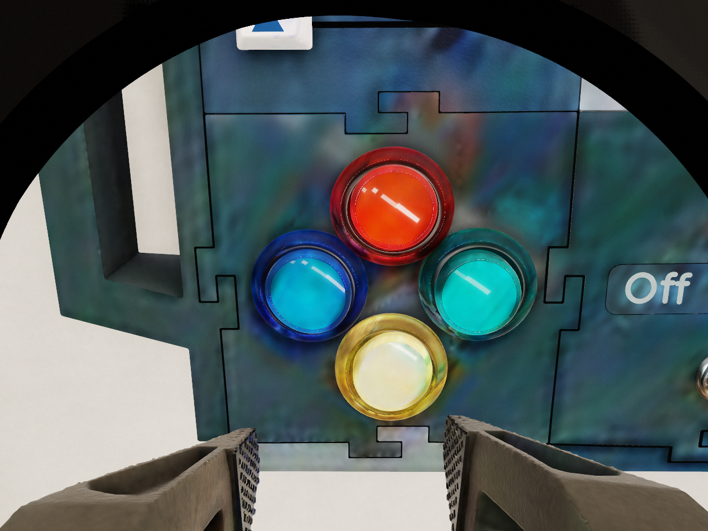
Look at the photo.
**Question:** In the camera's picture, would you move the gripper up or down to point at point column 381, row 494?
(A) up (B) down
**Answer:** B

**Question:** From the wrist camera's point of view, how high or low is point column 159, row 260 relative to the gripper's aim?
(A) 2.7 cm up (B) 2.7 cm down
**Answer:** A

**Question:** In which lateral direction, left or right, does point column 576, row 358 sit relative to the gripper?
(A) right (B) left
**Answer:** A

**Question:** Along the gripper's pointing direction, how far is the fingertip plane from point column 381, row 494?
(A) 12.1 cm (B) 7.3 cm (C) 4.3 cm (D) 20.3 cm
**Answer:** A

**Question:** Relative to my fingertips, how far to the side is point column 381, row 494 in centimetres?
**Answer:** 1.4 cm right

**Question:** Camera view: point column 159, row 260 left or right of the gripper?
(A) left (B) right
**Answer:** A

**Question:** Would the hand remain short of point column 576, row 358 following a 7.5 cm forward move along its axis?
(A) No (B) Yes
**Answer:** A

